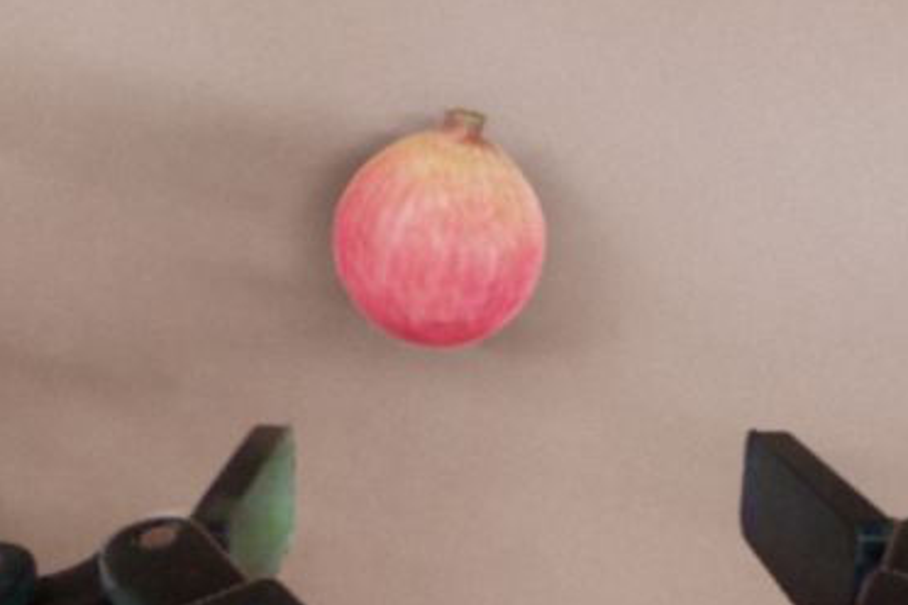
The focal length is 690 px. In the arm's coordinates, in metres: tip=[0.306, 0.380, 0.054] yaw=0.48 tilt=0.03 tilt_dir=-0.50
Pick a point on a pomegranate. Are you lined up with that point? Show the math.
Pomegranate: pixel (428, 242)
Spot straight below the gripper: (492, 328)
Offset right in the image ≈ -0.021 m
Offset up in the image ≈ 0.033 m
Image right, in the arm's axes = (cos(yaw), sin(yaw)) = (cos(0.48), sin(0.48)) = (0.887, 0.462)
Image up, in the arm's axes = (-sin(yaw), cos(yaw)) = (-0.462, 0.887)
Move = offset right · image right + offset up · image up = -0.021 · (0.887, 0.462) + 0.033 · (-0.462, 0.887) = (-0.034, 0.020) m
Target = tip + move = (0.306, 0.380) + (-0.034, 0.020) = (0.272, 0.400) m
Distance to move = √((-0.034)² + 0.020²) = 0.039 m
Lined up (within 0.02 m)? 0.039 ≥ 0.02, so no
